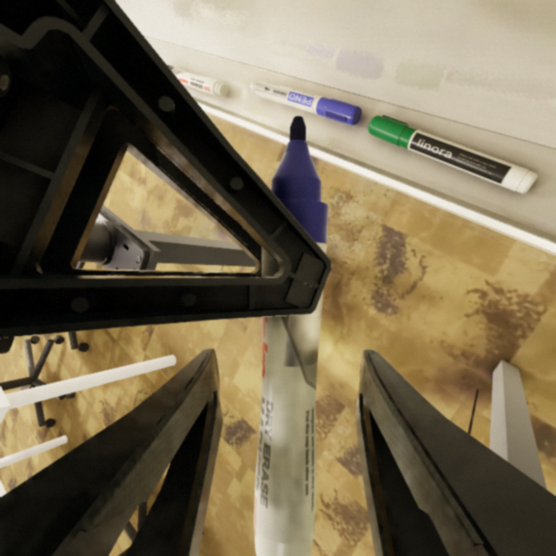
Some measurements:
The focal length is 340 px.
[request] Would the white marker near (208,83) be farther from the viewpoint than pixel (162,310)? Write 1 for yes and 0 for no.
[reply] 1
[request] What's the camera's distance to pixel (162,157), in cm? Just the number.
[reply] 8.6
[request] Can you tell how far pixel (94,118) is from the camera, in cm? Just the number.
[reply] 6.2
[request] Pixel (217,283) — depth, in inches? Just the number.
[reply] 2.7
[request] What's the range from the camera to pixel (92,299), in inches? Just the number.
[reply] 2.4
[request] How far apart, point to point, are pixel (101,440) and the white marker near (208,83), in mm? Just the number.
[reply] 429
